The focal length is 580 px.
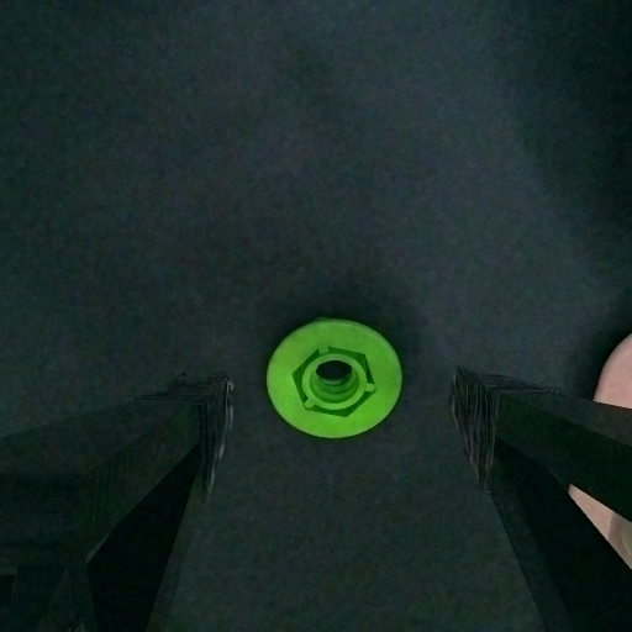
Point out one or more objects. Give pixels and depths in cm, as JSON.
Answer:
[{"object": "small green toy", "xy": [352, 407], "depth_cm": 15.5}]

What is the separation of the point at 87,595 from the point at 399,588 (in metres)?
0.153

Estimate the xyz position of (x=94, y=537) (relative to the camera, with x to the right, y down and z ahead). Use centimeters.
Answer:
(-2.7, 2.7, 7.1)

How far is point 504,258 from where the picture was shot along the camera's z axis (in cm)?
15.0

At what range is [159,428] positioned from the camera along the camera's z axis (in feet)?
0.305

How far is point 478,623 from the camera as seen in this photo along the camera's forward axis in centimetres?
20.6

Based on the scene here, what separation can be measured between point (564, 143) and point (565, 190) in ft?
0.037

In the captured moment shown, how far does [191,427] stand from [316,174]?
2.67 inches

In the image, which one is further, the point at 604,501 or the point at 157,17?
the point at 157,17

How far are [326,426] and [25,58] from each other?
0.113m

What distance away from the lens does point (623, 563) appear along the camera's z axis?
3.90 inches

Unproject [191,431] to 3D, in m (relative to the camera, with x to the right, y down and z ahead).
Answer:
(-0.024, 0.022, 0.112)

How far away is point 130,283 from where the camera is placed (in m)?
0.153

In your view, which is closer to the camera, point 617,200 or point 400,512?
point 617,200

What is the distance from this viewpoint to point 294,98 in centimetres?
13.5

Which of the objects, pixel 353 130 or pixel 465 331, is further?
pixel 465 331

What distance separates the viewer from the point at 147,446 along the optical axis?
8.8 centimetres

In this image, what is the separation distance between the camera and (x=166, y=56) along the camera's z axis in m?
0.131
